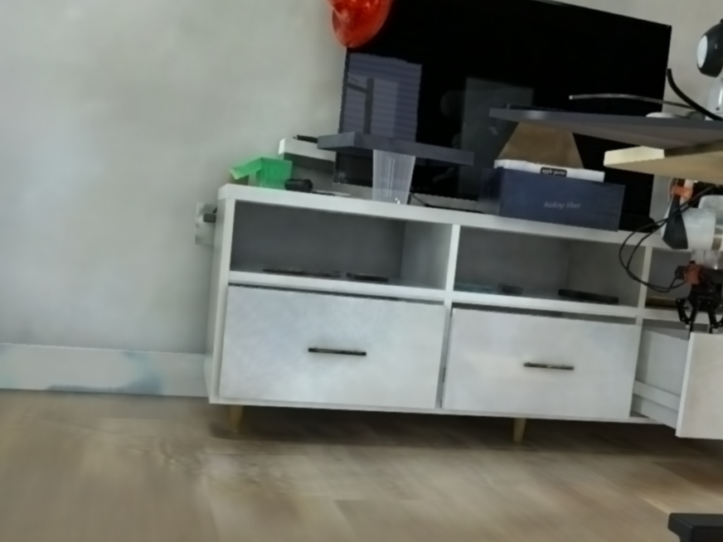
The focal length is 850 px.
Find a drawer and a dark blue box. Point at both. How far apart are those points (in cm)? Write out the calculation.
Drawer: pixel (290, 351), depth ~ 197.3 cm
Dark blue box: pixel (523, 195), depth ~ 205.7 cm
Difference in the image plane ~ 66.7 cm
Depth difference = 205.7 - 197.3 = 8.4 cm
Distance = sqrt(difference in the image plane**2 + depth difference**2) = sqrt(66.7**2 + 8.4**2) = 67.2 cm
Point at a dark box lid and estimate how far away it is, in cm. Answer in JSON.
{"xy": [359, 144], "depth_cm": 192.0}
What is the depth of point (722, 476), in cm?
214.1
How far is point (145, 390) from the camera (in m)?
2.341
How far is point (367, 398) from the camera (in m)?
2.038
